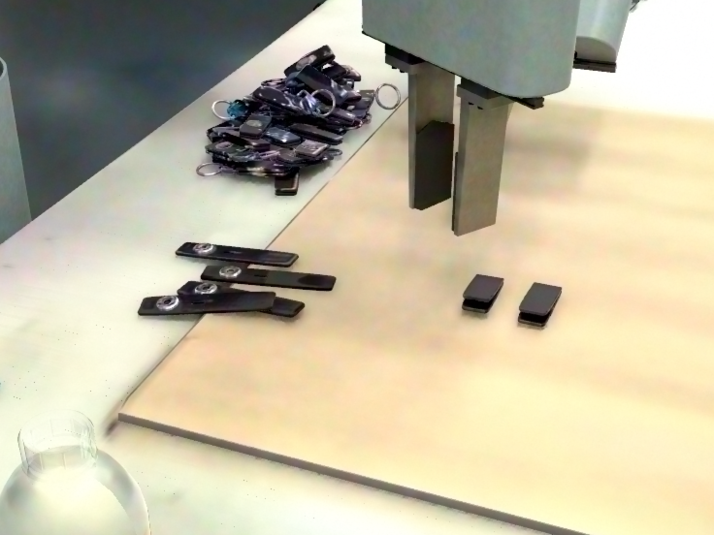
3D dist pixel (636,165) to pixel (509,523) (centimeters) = 44.9
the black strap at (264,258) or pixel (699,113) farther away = pixel (699,113)
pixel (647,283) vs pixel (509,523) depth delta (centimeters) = 19.7
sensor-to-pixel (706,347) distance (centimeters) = 71.5
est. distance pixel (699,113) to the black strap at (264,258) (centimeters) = 48.0
